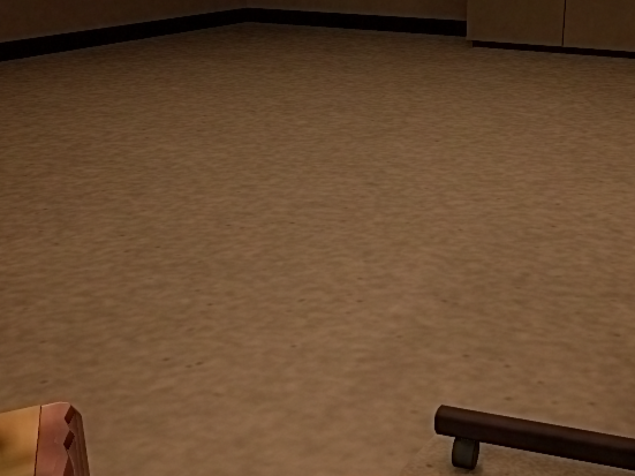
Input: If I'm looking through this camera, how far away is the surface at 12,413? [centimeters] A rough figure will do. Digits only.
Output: 12
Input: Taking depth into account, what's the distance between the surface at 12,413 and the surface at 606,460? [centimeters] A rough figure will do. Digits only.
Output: 123
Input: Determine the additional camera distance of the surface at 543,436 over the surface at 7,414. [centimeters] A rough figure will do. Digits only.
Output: 114
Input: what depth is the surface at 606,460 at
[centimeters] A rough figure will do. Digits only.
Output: 123
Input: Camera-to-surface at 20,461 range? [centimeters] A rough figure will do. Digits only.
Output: 11
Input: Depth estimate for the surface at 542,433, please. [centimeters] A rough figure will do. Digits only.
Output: 126
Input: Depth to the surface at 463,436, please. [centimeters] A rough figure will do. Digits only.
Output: 131
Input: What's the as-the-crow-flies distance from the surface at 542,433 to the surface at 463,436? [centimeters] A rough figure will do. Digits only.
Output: 11
